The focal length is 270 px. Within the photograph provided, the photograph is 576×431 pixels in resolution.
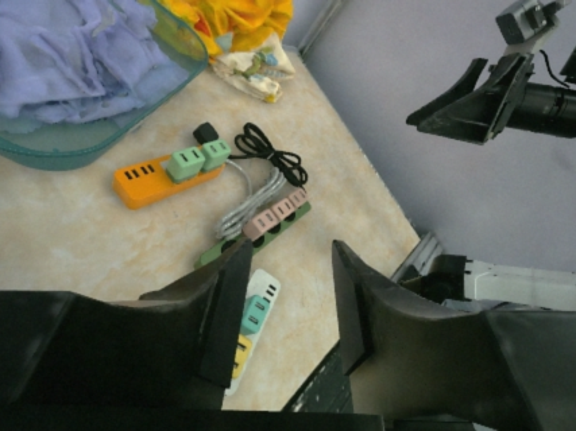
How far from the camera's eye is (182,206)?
0.417 meters

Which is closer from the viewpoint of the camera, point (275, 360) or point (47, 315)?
point (47, 315)

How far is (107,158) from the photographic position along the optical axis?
387 millimetres

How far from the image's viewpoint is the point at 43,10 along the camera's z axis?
0.360 metres

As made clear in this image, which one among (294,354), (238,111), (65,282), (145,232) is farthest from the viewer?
(238,111)

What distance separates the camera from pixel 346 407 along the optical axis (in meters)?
0.416

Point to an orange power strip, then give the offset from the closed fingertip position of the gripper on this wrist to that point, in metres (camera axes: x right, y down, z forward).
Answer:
(135,194), offset (-0.199, -0.039, 0.211)

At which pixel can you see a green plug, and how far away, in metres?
(188,159), 0.366 metres

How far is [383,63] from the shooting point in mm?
770

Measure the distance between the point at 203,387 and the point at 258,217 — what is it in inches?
12.05

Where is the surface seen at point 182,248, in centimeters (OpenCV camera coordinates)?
(-15.0, 4.7, 38.9)

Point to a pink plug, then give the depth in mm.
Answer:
(282, 213), 421 mm

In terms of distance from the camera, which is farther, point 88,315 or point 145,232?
point 145,232

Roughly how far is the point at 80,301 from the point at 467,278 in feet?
1.881

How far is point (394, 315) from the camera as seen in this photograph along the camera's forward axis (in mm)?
61

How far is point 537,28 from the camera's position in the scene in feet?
0.999

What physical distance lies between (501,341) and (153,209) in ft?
1.381

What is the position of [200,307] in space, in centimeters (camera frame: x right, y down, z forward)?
(-2.6, 2.7, 8.0)

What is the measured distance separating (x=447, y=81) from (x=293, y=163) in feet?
1.594

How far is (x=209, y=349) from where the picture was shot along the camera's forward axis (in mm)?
84

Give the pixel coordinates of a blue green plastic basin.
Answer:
[50,147]
